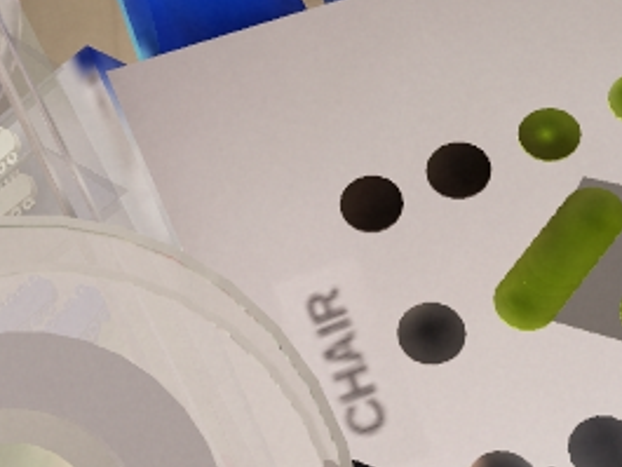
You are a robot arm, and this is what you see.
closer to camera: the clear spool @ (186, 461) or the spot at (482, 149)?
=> clear spool @ (186, 461)
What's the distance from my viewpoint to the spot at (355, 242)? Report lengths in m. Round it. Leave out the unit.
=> 0.24
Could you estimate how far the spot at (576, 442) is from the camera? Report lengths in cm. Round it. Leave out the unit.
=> 22
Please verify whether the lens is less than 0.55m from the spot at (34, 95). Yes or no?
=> Yes.
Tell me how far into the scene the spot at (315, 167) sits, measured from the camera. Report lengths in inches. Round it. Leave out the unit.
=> 10
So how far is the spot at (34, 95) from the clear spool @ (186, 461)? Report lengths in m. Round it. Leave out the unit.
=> 0.15
